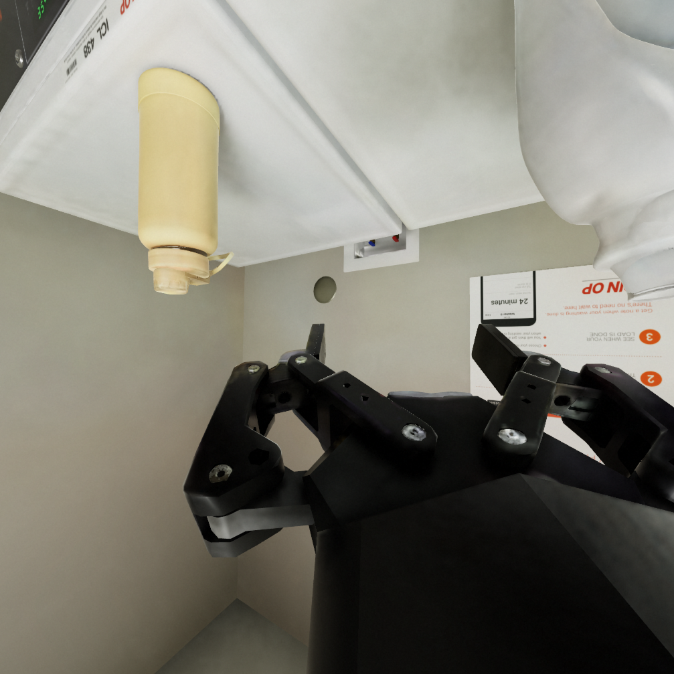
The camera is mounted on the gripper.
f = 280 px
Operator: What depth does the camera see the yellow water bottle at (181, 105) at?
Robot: about 32.9 cm
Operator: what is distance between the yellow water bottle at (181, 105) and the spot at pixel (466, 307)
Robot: about 76.5 cm
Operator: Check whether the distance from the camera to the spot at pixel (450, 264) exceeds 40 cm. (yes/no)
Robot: yes
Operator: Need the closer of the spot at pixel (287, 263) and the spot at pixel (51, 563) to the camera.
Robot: the spot at pixel (51, 563)
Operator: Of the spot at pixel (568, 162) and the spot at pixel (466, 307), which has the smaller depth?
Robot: the spot at pixel (568, 162)
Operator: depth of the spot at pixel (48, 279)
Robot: about 74.5 cm
